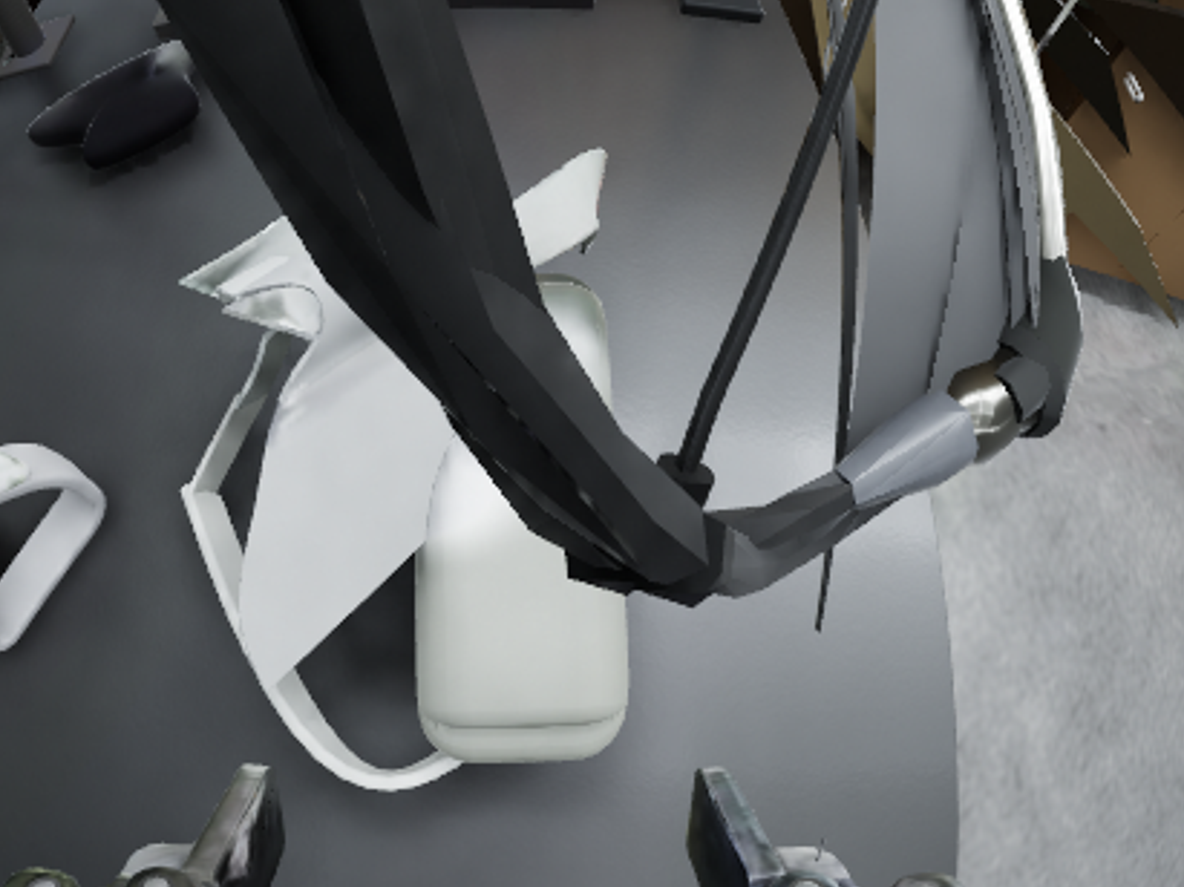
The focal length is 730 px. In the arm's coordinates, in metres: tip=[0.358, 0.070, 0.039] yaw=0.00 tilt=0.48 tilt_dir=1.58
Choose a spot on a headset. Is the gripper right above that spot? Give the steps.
Headset: at (373, 421)
Spot straight below the gripper: (486, 753)
Offset right in the image ≈ -0.035 m
Offset up in the image ≈ 0.100 m
Image right, in the arm's axes = (cos(yaw), sin(yaw)) = (cos(0.00), sin(0.00)) = (1.000, 0.000)
Image up, in the arm's axes = (-sin(yaw), cos(yaw)) = (0.000, 1.000)
Move = offset right · image right + offset up · image up = -0.035 · (1.000, 0.000) + 0.100 · (0.000, 1.000) = (-0.035, 0.100) m
New position = tip + move = (0.358, 0.070) + (-0.035, 0.100) = (0.323, 0.170) m
Length of the move = √((-0.035)² + 0.100²) = 0.106 m
Lined up (within 0.02 m)? 0.106 ≥ 0.02, so no
